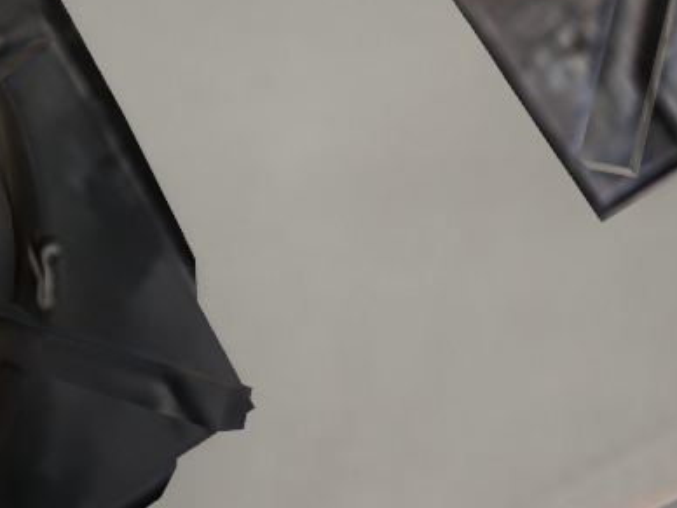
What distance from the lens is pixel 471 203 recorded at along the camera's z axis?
355mm

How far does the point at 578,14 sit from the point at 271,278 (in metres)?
0.115

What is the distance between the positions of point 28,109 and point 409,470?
0.551ft

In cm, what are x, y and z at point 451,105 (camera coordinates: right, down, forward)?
(3.1, -4.2, 35.8)

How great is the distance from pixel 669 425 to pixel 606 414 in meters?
0.016

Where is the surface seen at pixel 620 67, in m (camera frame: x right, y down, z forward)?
(0.071, -0.047, 0.327)

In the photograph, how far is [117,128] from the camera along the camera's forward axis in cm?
39.6

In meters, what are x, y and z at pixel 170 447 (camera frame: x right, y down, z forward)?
(-0.052, 0.059, 0.388)

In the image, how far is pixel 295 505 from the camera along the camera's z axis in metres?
0.373

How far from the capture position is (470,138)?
356 millimetres

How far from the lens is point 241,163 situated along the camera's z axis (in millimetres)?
382

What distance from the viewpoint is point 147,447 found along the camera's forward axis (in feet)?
1.281

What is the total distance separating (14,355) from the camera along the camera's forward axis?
397mm

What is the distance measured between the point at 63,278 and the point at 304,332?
8.4 centimetres

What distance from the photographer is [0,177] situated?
489 millimetres

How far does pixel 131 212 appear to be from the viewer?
39.4 cm
